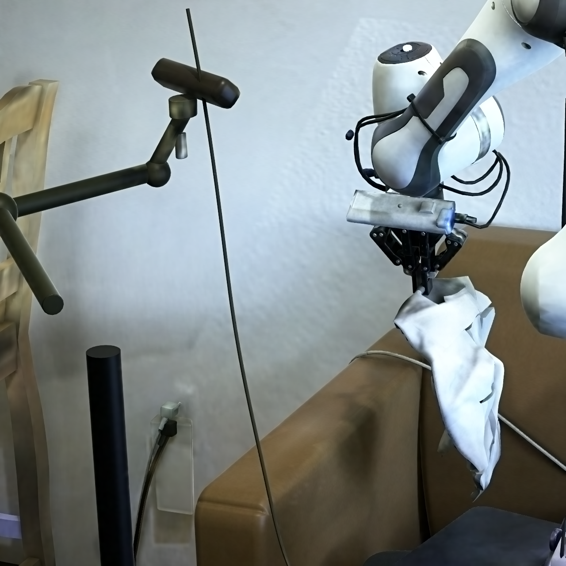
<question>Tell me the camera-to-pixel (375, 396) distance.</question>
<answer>324 cm</answer>
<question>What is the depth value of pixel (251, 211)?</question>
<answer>365 cm</answer>
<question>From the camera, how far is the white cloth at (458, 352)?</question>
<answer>293 cm</answer>
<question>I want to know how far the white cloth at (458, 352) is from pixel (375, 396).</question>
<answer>33 cm</answer>
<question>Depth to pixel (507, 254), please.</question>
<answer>333 cm</answer>
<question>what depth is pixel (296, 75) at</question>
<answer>353 cm</answer>
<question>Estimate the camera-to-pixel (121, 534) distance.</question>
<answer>209 cm</answer>
